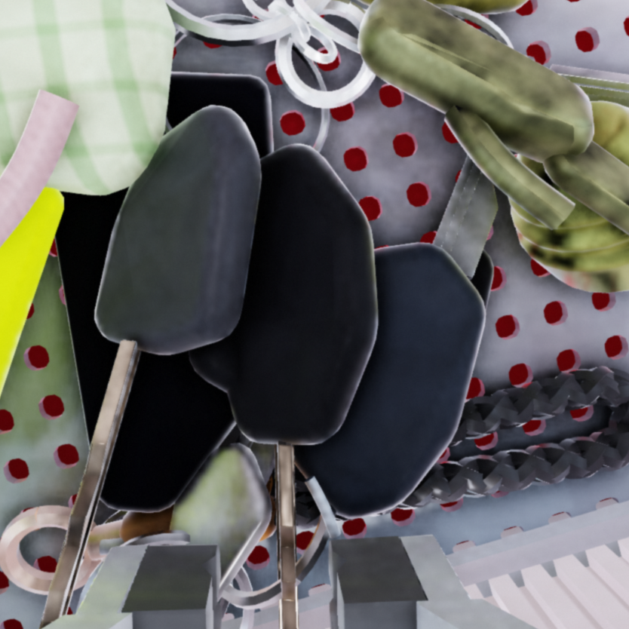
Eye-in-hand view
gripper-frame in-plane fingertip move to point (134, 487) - 2.2 cm left, then 1.1 cm up
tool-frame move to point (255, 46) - 0.3 cm left, then 8.4 cm up, then 2.0 cm forward
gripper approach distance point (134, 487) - 0.8 cm
